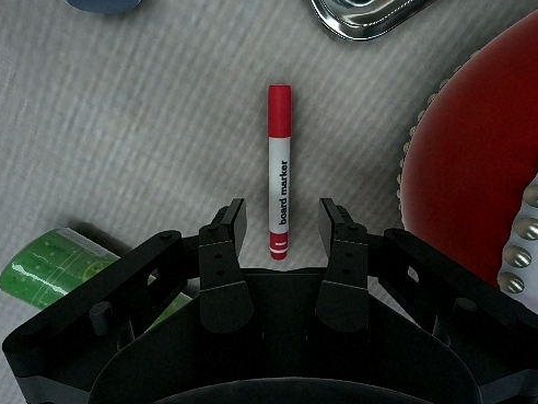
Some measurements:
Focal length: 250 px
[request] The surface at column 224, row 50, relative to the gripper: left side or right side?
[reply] left
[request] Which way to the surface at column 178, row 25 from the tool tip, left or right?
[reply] left
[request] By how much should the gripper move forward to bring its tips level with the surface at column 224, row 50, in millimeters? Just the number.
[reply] 64
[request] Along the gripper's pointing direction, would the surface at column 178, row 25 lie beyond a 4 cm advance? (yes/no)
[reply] Yes.
